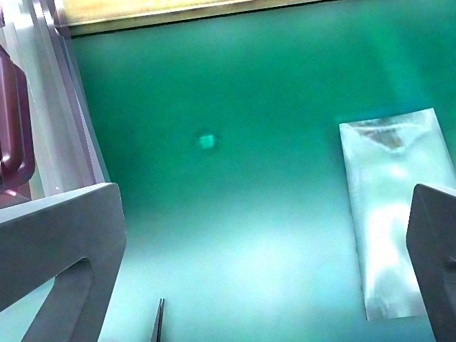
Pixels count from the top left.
[request] Gripper fingertips — closer to pixel column 155, row 311 or the plastic tray at pixel column 23, row 75?
[reply] It's the plastic tray at pixel column 23, row 75 that's closer.
[request] You're trying to reach pixel column 135, row 61. Move left or right?
[reply] Easy: left.
[request] how far ahead of the gripper tips is pixel column 135, row 61 along its axis
[reply] Something like 17.1cm.
